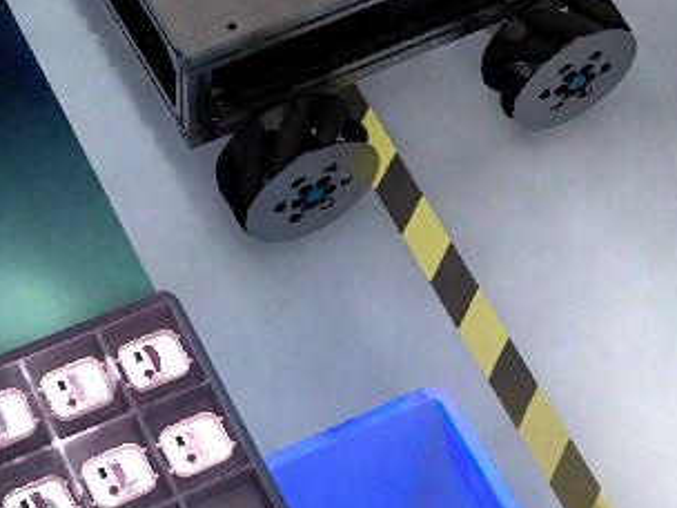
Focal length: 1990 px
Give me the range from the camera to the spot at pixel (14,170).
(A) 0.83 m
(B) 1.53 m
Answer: (B) 1.53 m
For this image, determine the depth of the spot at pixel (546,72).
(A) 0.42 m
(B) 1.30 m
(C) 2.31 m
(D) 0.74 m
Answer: (C) 2.31 m
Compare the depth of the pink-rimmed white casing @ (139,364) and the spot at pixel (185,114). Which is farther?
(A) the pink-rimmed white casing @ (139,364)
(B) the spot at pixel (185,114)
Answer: (B) the spot at pixel (185,114)
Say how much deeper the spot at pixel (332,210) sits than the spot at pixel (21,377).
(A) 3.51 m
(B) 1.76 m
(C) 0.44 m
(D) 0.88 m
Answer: (D) 0.88 m
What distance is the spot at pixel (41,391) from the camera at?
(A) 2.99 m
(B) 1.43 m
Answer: (B) 1.43 m
